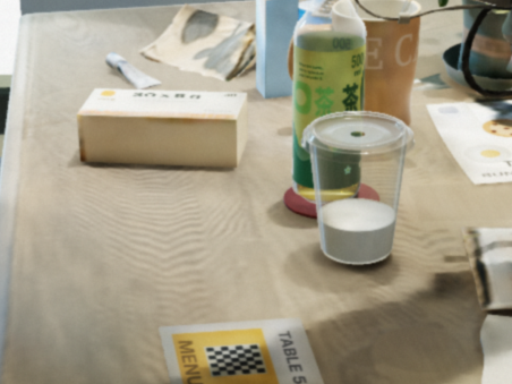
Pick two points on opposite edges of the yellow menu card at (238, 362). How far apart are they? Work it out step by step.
Actual size: about 11.0 cm
Edges: (167, 367), (314, 357)
Apparent size = sqrt((314 - 167)^2 + (367 - 357)^2) = 147 px
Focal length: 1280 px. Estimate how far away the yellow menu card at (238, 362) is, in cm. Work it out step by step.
Distance = focal length * actual size / apparent size = 1280 * 11.0 / 147 = 95.8 cm
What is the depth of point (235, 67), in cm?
152.7
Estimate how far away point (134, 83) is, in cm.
150.9
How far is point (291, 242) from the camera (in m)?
1.131
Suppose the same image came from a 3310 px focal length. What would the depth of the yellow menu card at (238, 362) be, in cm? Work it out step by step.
Distance = focal length * actual size / apparent size = 3310 * 11.0 / 147 = 247.7 cm
